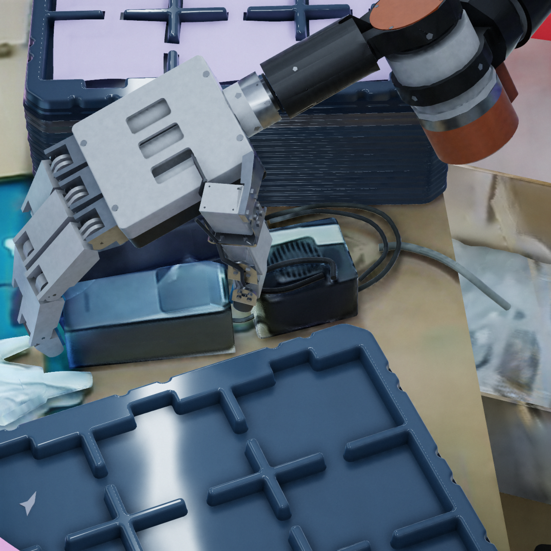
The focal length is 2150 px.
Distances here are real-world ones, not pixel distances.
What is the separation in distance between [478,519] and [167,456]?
0.740 feet

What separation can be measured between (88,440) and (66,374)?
157mm

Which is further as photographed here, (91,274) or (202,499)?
(91,274)

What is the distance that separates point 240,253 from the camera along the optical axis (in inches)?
62.59

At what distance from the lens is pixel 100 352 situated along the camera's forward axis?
1.69m

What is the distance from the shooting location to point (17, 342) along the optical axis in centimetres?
170.0

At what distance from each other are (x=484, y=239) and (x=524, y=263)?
50mm

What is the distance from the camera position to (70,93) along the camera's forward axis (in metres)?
1.73

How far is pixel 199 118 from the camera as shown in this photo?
5.208 ft

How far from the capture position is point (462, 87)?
1589 mm

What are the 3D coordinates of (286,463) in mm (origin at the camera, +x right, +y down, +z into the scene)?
(8, 131, 1501)

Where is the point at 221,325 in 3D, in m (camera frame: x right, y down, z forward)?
(-0.042, 0.039, 1.681)

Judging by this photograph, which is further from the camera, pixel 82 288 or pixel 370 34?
pixel 82 288

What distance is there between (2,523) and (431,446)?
11.92 inches

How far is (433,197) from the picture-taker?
1821 millimetres

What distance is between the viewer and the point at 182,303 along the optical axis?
1668mm

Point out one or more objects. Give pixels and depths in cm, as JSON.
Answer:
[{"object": "dark trays", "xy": [332, 124], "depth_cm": 174.8}, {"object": "rectangular box", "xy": [201, 318], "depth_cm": 167.3}]

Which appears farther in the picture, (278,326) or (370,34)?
(278,326)
